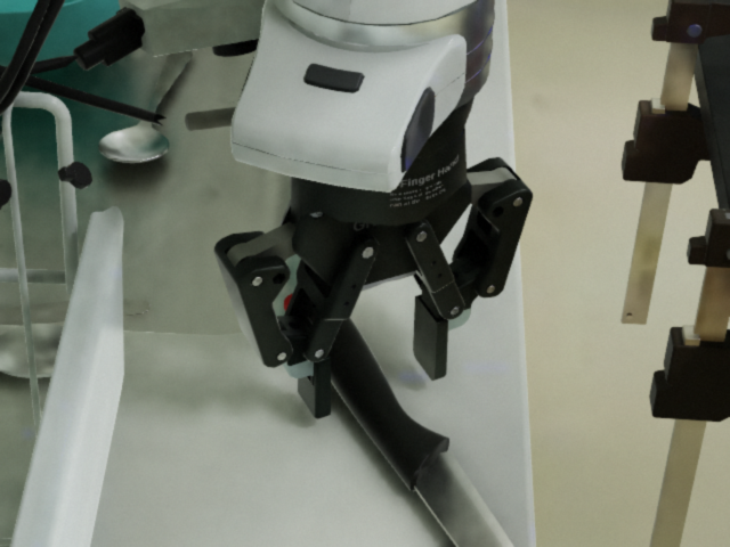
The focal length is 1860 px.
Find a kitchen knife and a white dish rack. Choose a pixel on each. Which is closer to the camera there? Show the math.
Kitchen knife: at (448, 484), depth ≈ 81.3 cm
White dish rack: at (53, 516), depth ≈ 62.4 cm
Comparison: 62.4 < 81.3
Closer: white dish rack
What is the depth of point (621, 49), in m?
2.701
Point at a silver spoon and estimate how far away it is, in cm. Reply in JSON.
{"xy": [139, 145], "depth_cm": 124.7}
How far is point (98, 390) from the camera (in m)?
0.723
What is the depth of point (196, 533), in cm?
79.7
